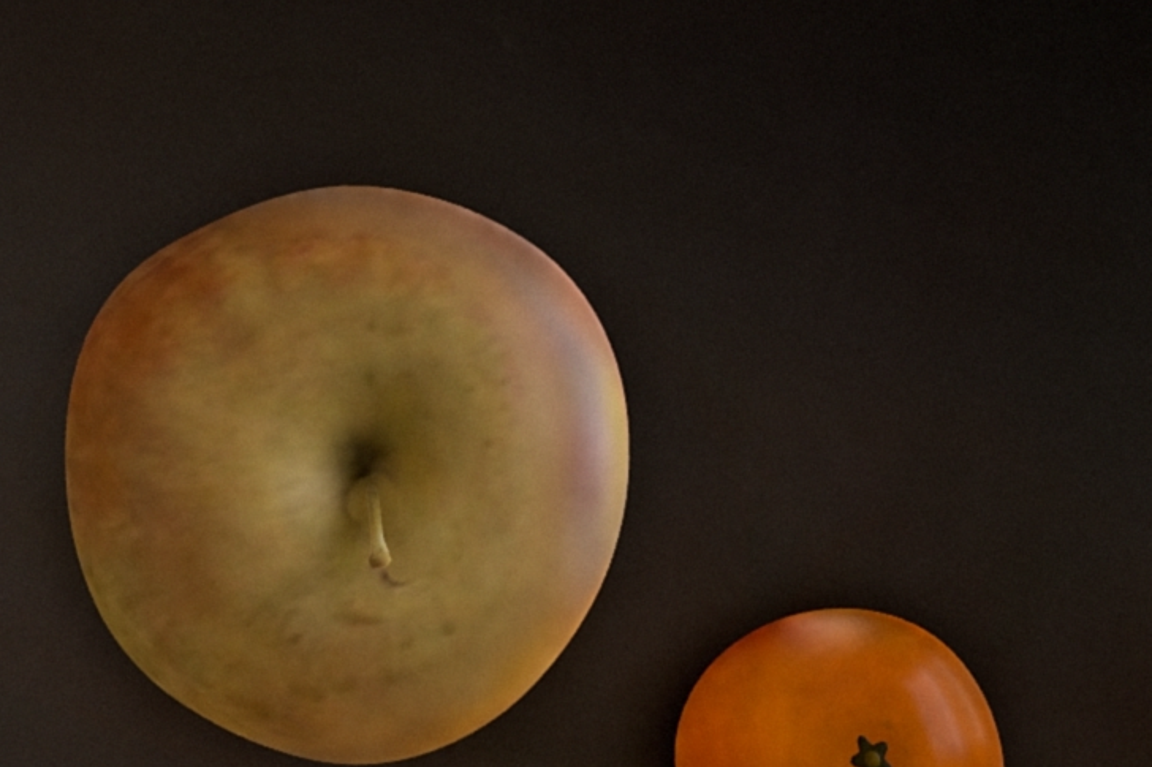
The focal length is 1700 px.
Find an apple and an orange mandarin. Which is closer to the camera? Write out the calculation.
Apple: at (328, 394), depth ≈ 20.6 cm
Orange mandarin: at (780, 763), depth ≈ 23.4 cm
Depths: 20.6 < 23.4
Closer: apple
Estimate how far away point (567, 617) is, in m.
0.213
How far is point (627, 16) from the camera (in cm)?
27.5
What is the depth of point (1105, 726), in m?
0.270
